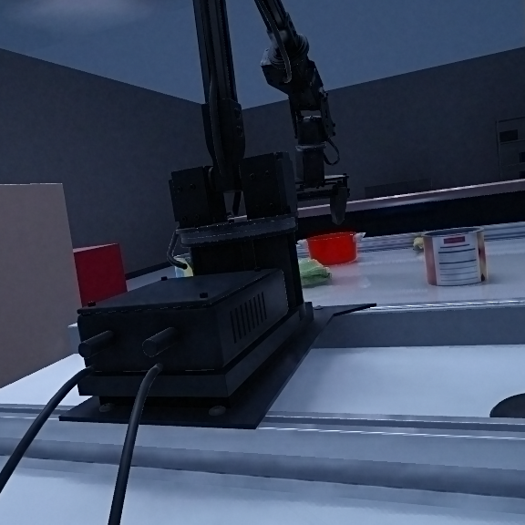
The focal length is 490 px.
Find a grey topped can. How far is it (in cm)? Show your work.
Location: (466, 264)
Edges: (453, 236), (457, 286)
Span in pixels = sqrt((457 - 453)^2 + (286 - 236)^2) = 50 px
Physical span ≈ 5.6 cm
Distance from the camera = focal length * physical span / span in pixels = 490 * 5.6 / 50 = 54.9 cm
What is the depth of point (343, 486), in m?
0.230
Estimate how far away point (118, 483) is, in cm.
17.0
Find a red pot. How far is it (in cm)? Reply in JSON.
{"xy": [334, 247], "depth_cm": 81.4}
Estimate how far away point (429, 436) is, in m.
0.212
